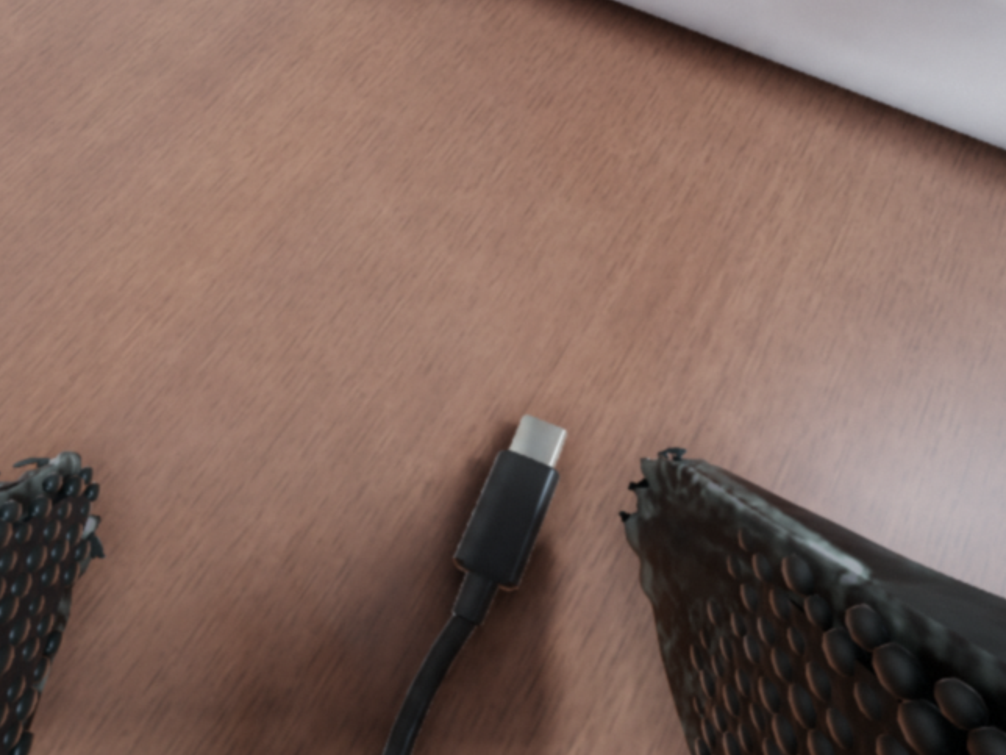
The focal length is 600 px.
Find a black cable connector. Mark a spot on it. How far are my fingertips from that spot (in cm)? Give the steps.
Where the fingertips would meet: pixel (367, 491), depth ≈ 8.4 cm
Black cable connector: pixel (511, 477), depth ≈ 10.0 cm
Ahead = object depth − fingertip depth = 10.0 − 8.4 = 1.6 cm
Right of the fingertips ≈ 2.2 cm
Down from the fingertips ≈ 0.0 cm
Straight-line distance = √(ahead² + right² + down²) = √(1.6² + 2.2² + 0.0²) = 2.7 cm
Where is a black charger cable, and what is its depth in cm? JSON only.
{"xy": [392, 752], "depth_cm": 8.8}
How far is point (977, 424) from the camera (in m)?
0.11
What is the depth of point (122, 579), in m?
0.10
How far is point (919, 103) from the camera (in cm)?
13.1
